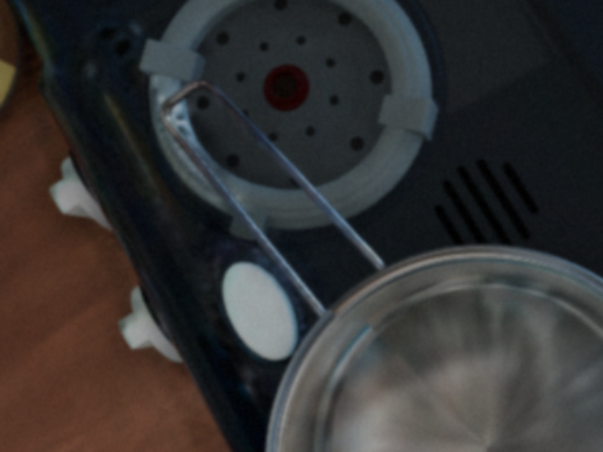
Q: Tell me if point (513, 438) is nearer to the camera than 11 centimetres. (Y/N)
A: N
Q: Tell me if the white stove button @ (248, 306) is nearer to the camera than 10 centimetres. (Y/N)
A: N
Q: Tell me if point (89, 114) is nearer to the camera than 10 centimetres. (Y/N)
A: N
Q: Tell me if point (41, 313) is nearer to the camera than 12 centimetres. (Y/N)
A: N
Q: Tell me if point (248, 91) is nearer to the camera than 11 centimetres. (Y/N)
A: N
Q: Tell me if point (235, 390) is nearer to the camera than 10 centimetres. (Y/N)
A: N
